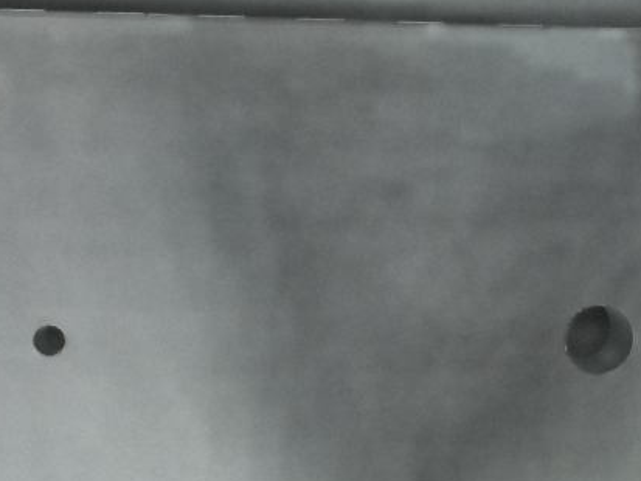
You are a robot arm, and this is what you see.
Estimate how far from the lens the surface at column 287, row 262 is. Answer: 10.9 cm
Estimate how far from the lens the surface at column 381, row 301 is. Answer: 11.0 cm
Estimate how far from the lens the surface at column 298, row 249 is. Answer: 10.9 cm
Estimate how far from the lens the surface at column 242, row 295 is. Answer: 11.0 cm
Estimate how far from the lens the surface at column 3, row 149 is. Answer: 10.9 cm
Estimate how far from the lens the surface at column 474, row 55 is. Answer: 10.7 cm
